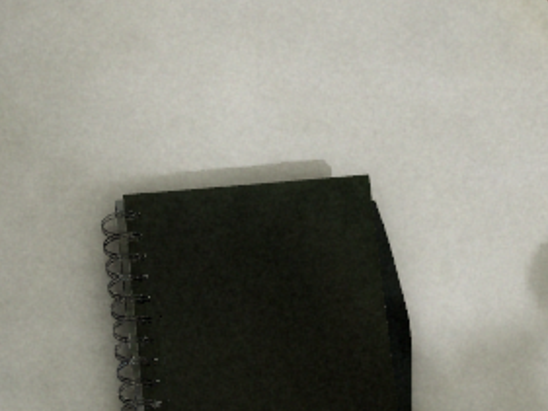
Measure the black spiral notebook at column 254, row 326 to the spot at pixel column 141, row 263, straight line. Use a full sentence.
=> The vector from the black spiral notebook at column 254, row 326 to the spot at pixel column 141, row 263 has a length of 0.2 feet.
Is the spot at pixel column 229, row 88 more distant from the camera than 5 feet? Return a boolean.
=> True
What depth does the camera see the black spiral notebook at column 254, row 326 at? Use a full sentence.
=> The camera sees the black spiral notebook at column 254, row 326 at a depth of 9.8 feet.
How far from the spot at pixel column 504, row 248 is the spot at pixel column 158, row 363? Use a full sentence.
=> The distance of the spot at pixel column 158, row 363 from the spot at pixel column 504, row 248 is about 0.7 feet.
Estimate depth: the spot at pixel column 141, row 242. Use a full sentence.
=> The spot at pixel column 141, row 242 lies at roughly 9.9 feet from the camera.
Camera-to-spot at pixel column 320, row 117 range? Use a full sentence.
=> The scene depth at the spot at pixel column 320, row 117 is 10.1 feet.
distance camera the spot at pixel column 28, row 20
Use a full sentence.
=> The camera's distance to the spot at pixel column 28, row 20 comes out to 10.2 feet.
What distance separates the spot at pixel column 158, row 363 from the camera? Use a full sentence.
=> The camera's distance to the spot at pixel column 158, row 363 comes out to 9.8 feet.
